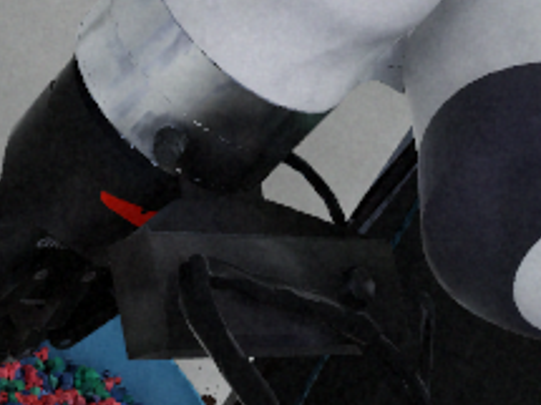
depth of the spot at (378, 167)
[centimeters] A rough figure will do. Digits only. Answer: 155
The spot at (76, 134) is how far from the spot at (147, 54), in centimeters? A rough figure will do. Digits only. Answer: 5
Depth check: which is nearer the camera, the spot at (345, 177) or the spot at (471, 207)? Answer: spot at (471, 207)
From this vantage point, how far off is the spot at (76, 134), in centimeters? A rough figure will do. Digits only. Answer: 75
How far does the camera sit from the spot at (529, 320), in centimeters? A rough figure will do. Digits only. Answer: 69
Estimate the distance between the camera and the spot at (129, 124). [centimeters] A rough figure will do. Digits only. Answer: 73
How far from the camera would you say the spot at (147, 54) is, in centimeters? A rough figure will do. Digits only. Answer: 72
